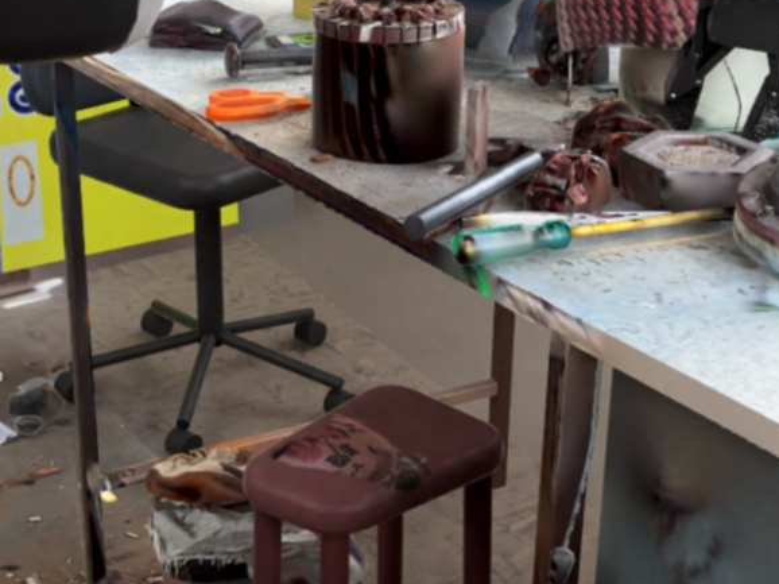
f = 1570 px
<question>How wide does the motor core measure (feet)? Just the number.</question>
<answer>0.4</answer>
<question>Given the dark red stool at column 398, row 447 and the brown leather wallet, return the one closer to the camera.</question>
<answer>dark red stool</answer>
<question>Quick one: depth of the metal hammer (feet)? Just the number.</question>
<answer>3.9</answer>
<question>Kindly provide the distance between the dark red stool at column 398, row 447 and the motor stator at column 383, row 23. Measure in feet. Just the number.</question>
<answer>1.3</answer>
